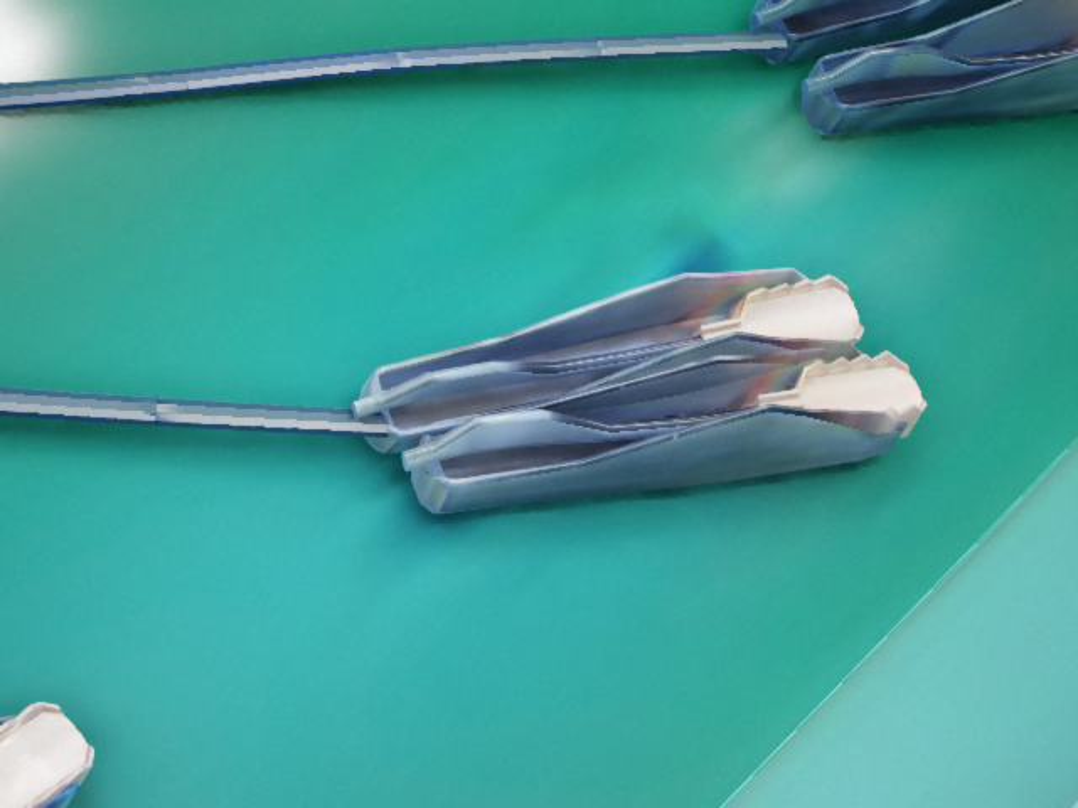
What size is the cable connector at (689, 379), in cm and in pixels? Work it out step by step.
Actual size ≈ 11.9 cm
Edges: (385, 426), (860, 353)
Apparent size = √((860 - 385)² + (426 - 353)²) = 481 px
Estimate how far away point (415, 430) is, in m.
0.64
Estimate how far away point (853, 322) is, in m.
0.69
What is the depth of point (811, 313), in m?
0.69
